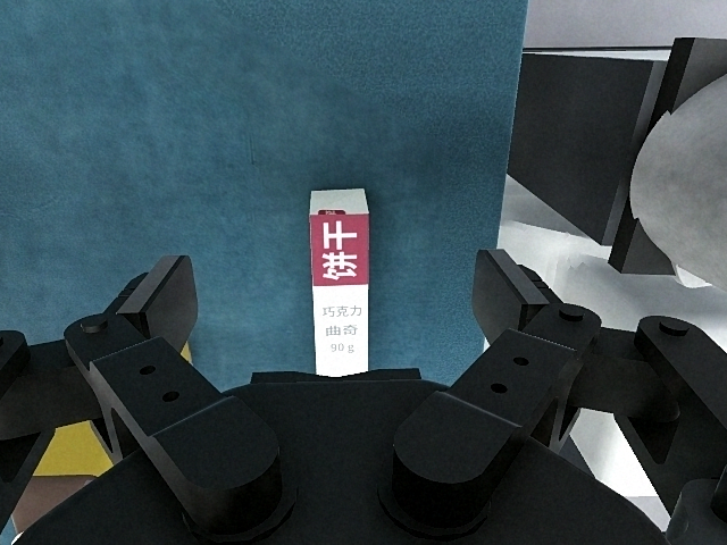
<question>In this picture, how far from the camera is the spot at x=489, y=284?
A. 2.7 inches B. 0.7 inches C. 1.4 inches D. 5.4 inches</question>
<answer>D.</answer>
<question>What is the Euclidean distance between the spot at x=111, y=391 and the long white box at x=345, y=266?
A. 26.4 inches B. 11.0 inches C. 17.1 inches</question>
<answer>B.</answer>
<question>I'd like the distance from the camera to the spot at x=111, y=391.
A. 3.0 inches B. 1.5 inches C. 0.8 inches</question>
<answer>A.</answer>
<question>Estimate, in the real 3D scene, the distance from the spot at x=644, y=252 to the spot at x=235, y=437.
A. 16.0 inches B. 33.4 inches C. 23.1 inches D. 48.4 inches</question>
<answer>A.</answer>
<question>Work out how far the long white box at x=345, y=266 is from the camera's viewpoint.
A. 13.9 inches B. 6.5 inches</question>
<answer>A.</answer>
<question>The spot at x=644, y=252 or the spot at x=403, y=433: which one is nearer the camera?
A. the spot at x=403, y=433 B. the spot at x=644, y=252</question>
<answer>A.</answer>
